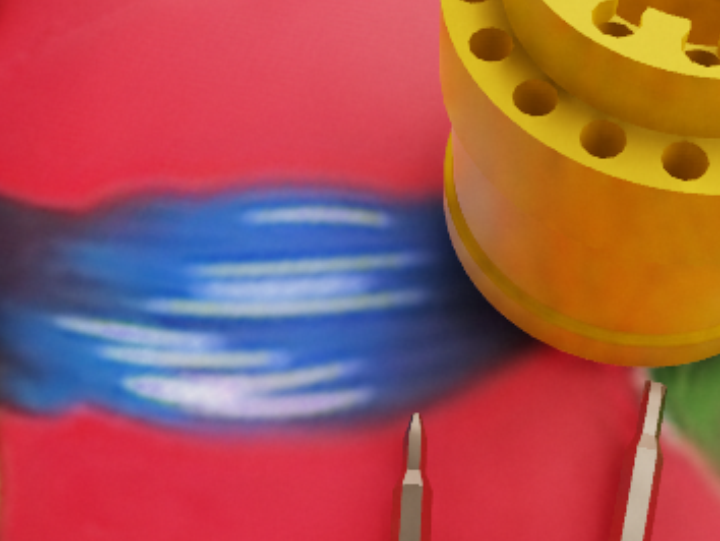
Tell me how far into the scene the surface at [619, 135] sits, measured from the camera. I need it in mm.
94
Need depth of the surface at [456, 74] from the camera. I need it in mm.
102
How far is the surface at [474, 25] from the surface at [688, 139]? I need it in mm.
24
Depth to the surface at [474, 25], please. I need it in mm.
100
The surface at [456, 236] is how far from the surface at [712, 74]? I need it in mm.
50
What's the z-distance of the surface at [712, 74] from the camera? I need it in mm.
85
